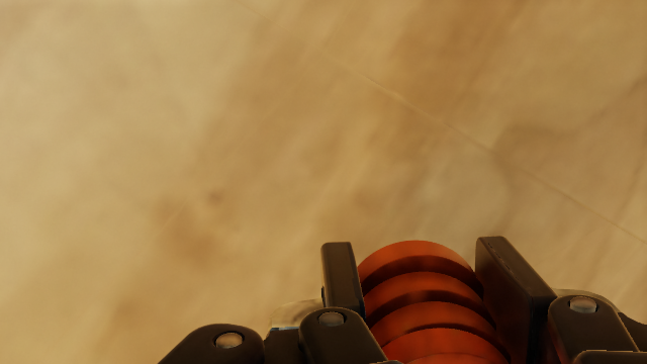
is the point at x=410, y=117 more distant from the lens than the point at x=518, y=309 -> Yes.
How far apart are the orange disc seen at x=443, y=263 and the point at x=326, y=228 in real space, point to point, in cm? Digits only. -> 6.2
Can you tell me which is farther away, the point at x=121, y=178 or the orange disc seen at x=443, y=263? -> point at x=121, y=178
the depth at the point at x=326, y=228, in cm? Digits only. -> 21.4
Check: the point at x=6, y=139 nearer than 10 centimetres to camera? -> No.
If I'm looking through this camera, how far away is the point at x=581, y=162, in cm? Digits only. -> 21.3
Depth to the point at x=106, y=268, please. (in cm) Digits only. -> 21.3
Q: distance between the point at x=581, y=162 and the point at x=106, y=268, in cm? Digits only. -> 15.6
